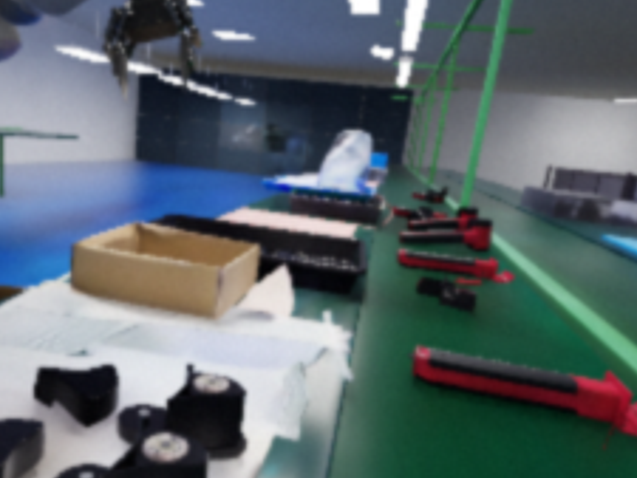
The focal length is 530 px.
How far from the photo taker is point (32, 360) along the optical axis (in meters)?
0.49

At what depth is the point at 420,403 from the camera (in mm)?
583

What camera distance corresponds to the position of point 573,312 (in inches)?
38.04

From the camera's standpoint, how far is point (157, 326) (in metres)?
0.63

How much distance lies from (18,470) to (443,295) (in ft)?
2.62

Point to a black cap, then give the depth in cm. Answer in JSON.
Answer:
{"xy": [103, 391], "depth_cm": 40.1}

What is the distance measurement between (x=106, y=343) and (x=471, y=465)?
15.36 inches

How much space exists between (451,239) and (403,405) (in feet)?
3.53

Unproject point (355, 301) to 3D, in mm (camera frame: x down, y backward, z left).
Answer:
(107, -885, -54)

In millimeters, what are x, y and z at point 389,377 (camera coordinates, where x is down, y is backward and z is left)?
(168, -637, -79)

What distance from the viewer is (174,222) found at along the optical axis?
3.847 ft

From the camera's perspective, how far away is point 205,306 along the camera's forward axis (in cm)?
67.7

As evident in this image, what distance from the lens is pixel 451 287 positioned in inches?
40.29

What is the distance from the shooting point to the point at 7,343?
52.0 centimetres

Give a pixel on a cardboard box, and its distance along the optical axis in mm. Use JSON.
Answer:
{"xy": [208, 289], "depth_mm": 674}
